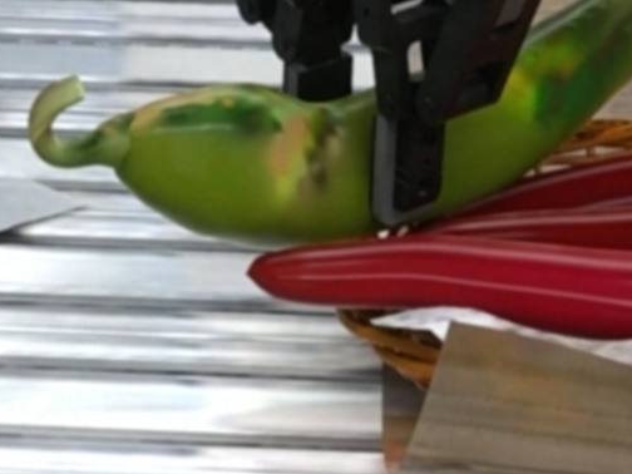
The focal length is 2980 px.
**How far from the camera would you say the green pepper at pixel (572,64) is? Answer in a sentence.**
Its depth is about 39 in.

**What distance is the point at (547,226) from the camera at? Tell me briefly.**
Somewhere near 37 in.

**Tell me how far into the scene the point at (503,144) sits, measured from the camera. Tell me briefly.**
Somewhere near 38 in.

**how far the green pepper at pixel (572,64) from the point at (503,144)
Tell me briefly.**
Estimated: 2 in.

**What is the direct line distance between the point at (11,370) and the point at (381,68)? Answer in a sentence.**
They're about 6 in apart.

